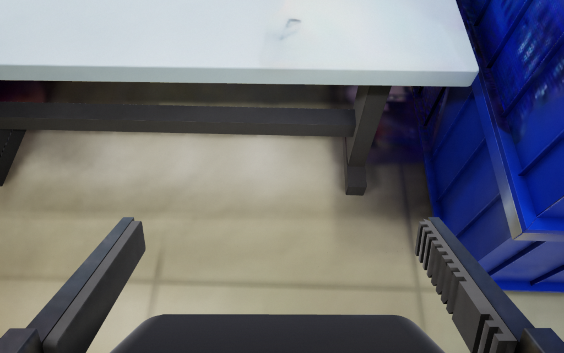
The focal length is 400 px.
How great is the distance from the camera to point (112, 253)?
0.114 meters

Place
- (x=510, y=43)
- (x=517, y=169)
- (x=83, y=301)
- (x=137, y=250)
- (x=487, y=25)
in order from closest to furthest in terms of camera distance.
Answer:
(x=83, y=301)
(x=137, y=250)
(x=517, y=169)
(x=510, y=43)
(x=487, y=25)

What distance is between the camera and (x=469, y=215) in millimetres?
714

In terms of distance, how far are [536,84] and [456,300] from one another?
0.541 meters

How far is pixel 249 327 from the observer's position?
0.095 ft

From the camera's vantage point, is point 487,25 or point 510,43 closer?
point 510,43

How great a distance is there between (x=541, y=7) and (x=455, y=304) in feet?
1.881

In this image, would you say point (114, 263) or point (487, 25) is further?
point (487, 25)

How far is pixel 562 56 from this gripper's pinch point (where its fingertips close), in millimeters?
510

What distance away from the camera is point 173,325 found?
0.029 meters

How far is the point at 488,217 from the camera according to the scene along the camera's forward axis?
0.647m

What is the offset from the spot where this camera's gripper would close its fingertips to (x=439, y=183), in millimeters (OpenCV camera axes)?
(340, -5, 724)

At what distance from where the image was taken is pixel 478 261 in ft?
2.224

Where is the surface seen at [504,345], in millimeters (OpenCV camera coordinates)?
(47, 35, 83)

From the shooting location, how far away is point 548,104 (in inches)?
19.83

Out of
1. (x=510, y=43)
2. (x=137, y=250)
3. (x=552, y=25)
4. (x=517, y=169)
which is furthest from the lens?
(x=510, y=43)

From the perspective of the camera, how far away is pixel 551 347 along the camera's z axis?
0.076 m

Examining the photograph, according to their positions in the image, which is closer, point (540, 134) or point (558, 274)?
point (540, 134)

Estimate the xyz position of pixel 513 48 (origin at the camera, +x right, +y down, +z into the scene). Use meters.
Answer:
(0.341, -0.188, 0.589)

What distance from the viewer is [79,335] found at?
0.092 m

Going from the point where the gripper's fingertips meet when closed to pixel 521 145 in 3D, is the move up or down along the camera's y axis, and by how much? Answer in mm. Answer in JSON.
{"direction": "up", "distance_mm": 63}

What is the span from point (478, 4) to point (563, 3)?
0.239 m

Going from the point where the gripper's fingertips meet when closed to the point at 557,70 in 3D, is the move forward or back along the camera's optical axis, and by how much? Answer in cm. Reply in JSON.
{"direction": "forward", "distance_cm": 35.4}

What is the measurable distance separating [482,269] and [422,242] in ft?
0.078

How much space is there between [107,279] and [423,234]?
0.094 meters

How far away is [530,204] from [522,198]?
11 millimetres

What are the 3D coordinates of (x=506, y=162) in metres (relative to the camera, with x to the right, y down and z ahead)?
(0.318, -0.019, 0.566)
